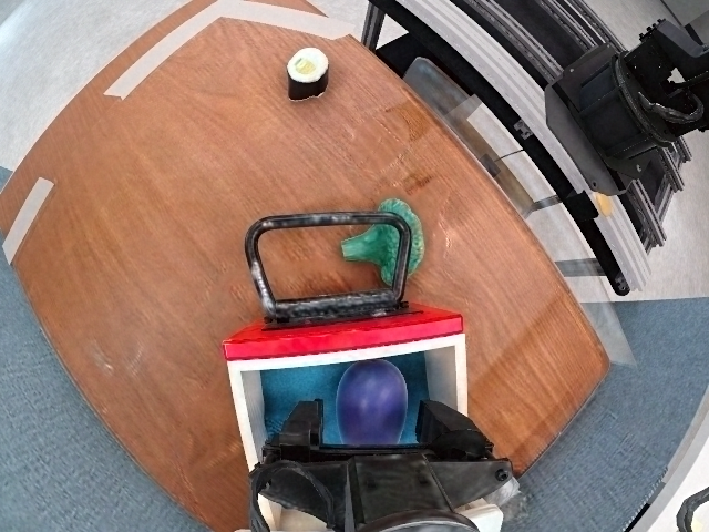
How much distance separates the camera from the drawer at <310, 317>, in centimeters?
approximately 17.0 cm
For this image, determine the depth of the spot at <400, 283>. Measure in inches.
approximately 7.2 in
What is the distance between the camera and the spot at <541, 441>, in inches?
approximately 9.4 in
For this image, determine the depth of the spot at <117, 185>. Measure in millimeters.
approximately 207 mm
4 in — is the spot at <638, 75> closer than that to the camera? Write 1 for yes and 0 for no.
0
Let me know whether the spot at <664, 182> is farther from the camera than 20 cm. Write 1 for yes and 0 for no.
1
